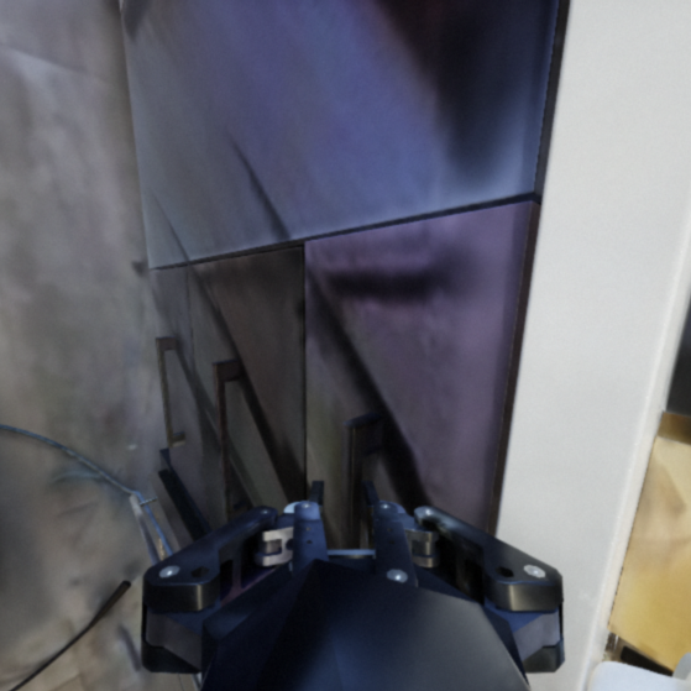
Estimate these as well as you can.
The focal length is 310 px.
Question: From the wrist camera's point of view, how high or low is the cabinet drawer near (268, 409) relative to the gripper's aim?
(1) down: 3.8 cm (2) up: 3.8 cm
Answer: (2)

Question: lateral offset of the cabinet drawer near (268, 409) from the gripper fingers?
(1) left: 7.2 cm (2) right: 7.2 cm
Answer: (1)

Question: What is the projected distance from the fingertips to the cabinet drawer near (268, 409) along the approach direction?
(1) 12.7 cm (2) 18.2 cm (3) 8.8 cm
Answer: (1)

Question: If the end effector travels 8.9 cm straight along where it's pointed, does it stop short of the spot at pixel (249, 359)?
(1) No (2) Yes
Answer: (2)

